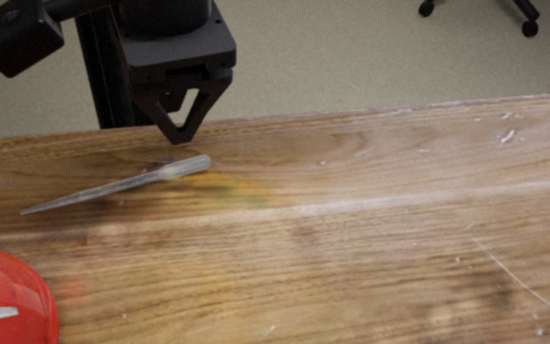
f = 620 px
Input: Camera-to-pixel [407, 28] range? Use cm.
Output: From the lens, pixel [407, 28] is about 218.4 centimetres away.
Input: I'd like the distance from the camera to pixel [278, 112]. Use cm.
Output: The z-distance from the camera to pixel [278, 112] is 186.1 centimetres.
Input: If I drew a straight line from pixel [407, 28] to the clear plastic pipette seen at [189, 166], how long would it be? Use cm.
Output: The Euclidean distance from pixel [407, 28] to the clear plastic pipette seen at [189, 166] measures 183.5 centimetres.
Input: What's the depth of the clear plastic pipette seen at [189, 166] in this frame? Use cm.
Output: The camera sees the clear plastic pipette seen at [189, 166] at a depth of 50.4 centimetres.
